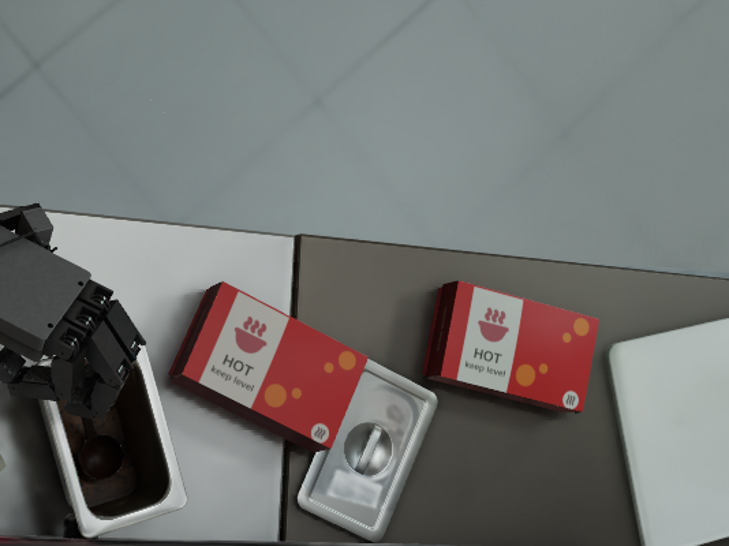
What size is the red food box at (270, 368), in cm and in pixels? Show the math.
Physical size ≈ 18.4 cm
Opposite edges: (188, 327), (348, 407)
Size in the image = √((348 − 188)² + (407 − 327)²) = 179 px
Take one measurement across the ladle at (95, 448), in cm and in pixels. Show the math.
Physical size ≈ 4.1 cm
Opposite edges: (80, 447), (122, 450)
Size in the image = √((122 − 80)² + (450 − 447)²) = 42 px
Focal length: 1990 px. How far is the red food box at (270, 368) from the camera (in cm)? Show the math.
Depth = focal length × physical size / size in the image = 1990 × 18.4 / 179 = 204.6 cm
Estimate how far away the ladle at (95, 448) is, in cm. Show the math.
Depth = focal length × physical size / size in the image = 1990 × 4.1 / 42 = 194.3 cm
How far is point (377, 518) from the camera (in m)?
2.14
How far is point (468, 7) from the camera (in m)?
3.12
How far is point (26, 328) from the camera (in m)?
1.74
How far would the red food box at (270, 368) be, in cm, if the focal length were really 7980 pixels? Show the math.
Depth = focal length × physical size / size in the image = 7980 × 18.4 / 179 = 820.3 cm
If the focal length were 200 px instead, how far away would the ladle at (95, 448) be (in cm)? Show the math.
Depth = focal length × physical size / size in the image = 200 × 4.1 / 42 = 19.5 cm
